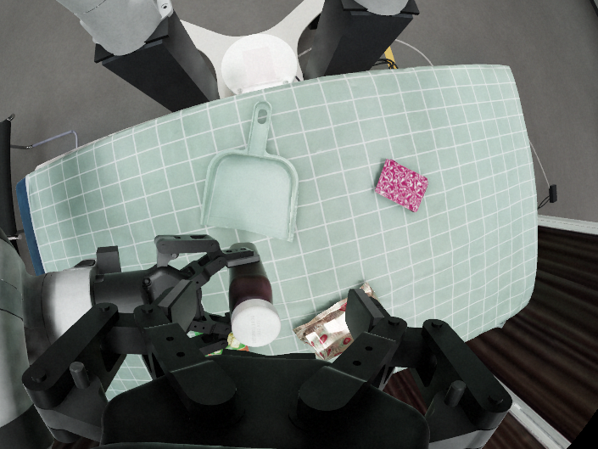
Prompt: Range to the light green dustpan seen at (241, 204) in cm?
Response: Approx. 41.6 cm

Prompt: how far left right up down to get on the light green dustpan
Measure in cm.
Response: 5.3 cm left and 3.0 cm up

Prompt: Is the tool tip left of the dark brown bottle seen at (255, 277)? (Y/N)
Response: N

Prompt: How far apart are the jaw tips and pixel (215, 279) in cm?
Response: Approx. 31.1 cm

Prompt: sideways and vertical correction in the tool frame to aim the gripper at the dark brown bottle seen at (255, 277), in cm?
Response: 1.6 cm left and 2.0 cm down

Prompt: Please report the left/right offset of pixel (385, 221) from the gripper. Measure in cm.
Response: 18.8 cm right

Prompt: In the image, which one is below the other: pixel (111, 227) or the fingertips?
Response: The fingertips

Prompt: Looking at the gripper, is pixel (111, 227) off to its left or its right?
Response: Left

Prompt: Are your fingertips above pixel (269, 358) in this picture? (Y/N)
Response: Y

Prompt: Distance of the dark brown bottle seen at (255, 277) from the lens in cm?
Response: Approx. 23.0 cm

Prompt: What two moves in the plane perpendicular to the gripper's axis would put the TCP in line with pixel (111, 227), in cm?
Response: 30.2 cm left and 1.6 cm down

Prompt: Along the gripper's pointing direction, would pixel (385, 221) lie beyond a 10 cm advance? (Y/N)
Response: Y

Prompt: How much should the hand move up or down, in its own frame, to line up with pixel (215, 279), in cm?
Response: 10.0 cm down

